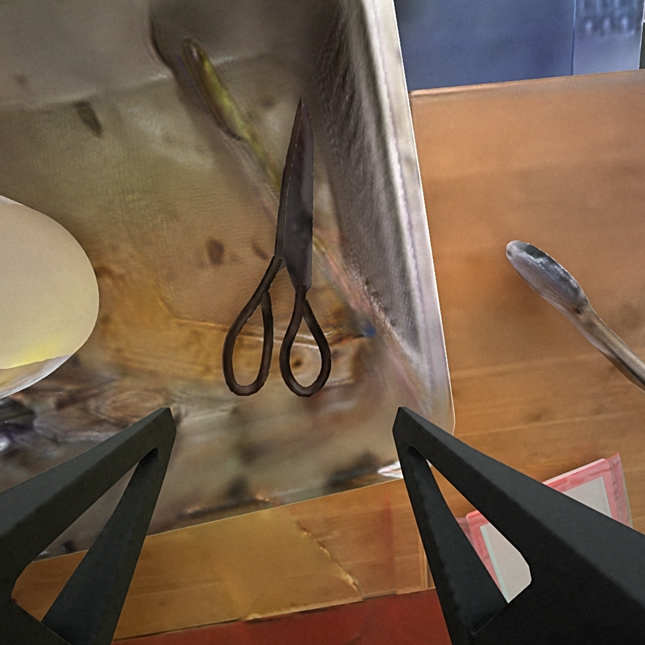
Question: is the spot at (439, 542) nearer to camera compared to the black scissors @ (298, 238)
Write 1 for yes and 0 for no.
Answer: 1

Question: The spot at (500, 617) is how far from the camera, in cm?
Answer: 5.4 centimetres

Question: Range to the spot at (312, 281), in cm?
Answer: 19.7 centimetres

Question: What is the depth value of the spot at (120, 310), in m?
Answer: 0.178 metres

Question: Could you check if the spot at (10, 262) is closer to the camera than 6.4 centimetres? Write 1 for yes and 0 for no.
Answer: 0

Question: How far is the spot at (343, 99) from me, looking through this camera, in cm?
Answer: 17.2 centimetres

